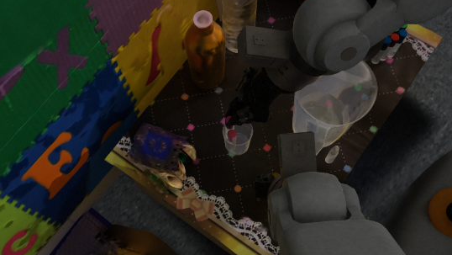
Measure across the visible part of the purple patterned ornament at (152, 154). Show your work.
Actual size ~ 11.3 cm
Endpoints: (132, 145), (185, 169)
Size in pixels = sqrt((185 - 132)**2 + (169 - 145)**2) = 58 px
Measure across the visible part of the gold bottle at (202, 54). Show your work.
Actual size ~ 7.1 cm
Endpoints: (187, 57), (225, 52)
Size in pixels = sqrt((225 - 187)**2 + (57 - 52)**2) = 38 px
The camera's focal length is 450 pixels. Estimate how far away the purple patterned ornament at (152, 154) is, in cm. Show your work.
Depth = focal length * actual size / size in pixels = 450 * 11.3 / 58 = 87.7 cm
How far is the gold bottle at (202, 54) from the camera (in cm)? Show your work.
Depth = focal length * actual size / size in pixels = 450 * 7.1 / 38 = 84.1 cm
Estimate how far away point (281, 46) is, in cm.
58.7
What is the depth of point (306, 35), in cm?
53.3
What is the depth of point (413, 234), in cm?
83.7
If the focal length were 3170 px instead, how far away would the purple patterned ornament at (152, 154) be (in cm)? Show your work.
Depth = focal length * actual size / size in pixels = 3170 * 11.3 / 58 = 617.6 cm
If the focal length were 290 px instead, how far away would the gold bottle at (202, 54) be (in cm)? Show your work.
Depth = focal length * actual size / size in pixels = 290 * 7.1 / 38 = 54.2 cm
